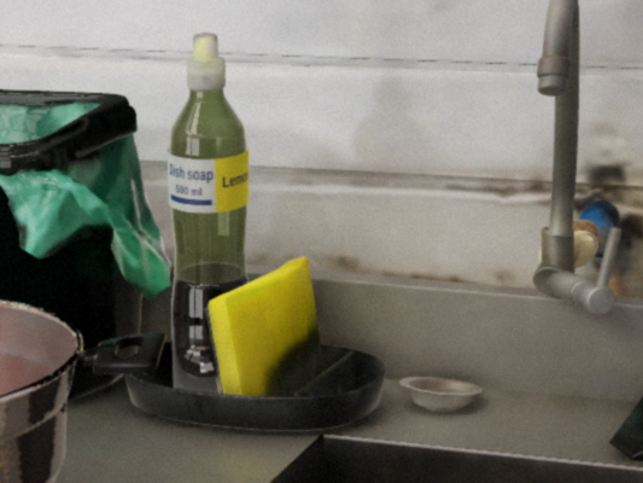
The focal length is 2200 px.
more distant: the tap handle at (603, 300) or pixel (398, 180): pixel (398, 180)
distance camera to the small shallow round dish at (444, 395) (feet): 5
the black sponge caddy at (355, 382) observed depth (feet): 5
